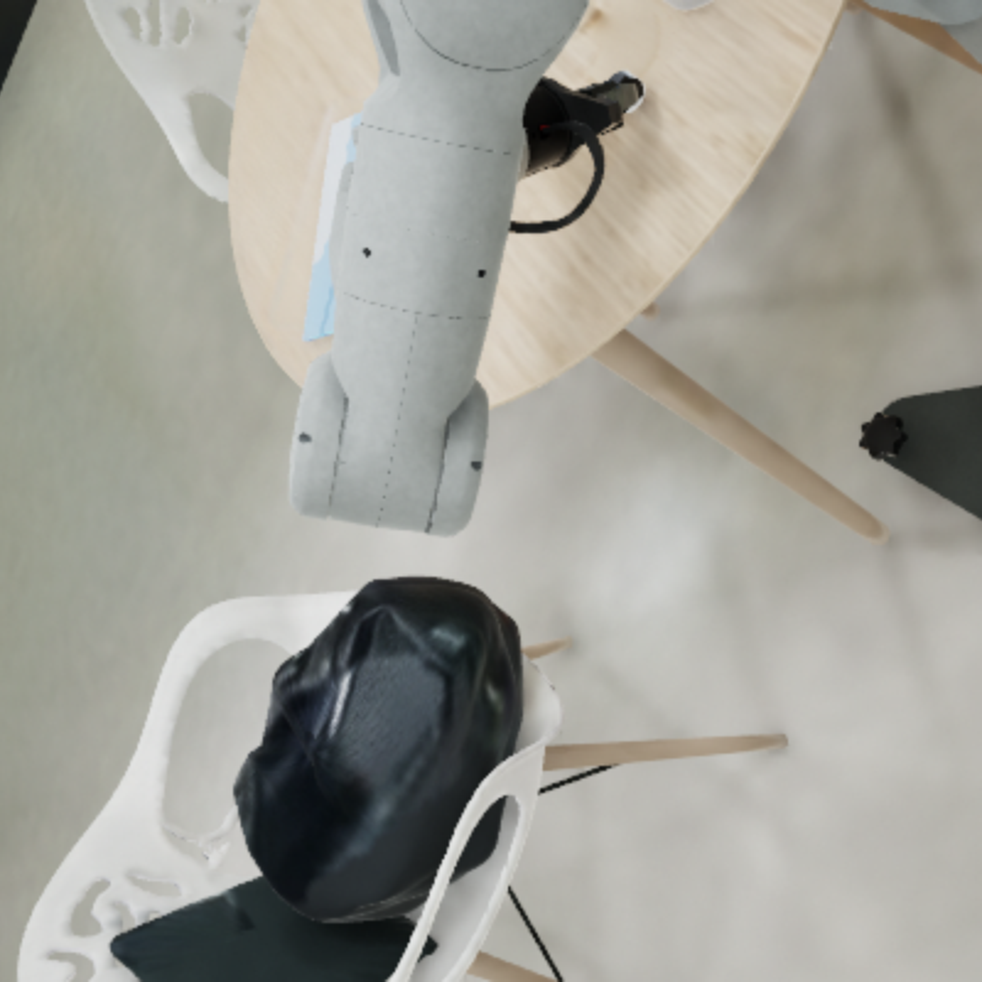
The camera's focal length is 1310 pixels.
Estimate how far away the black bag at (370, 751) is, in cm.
154.9
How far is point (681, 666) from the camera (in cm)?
201.5
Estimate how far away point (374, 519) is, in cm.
77.8
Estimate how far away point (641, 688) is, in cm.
206.0
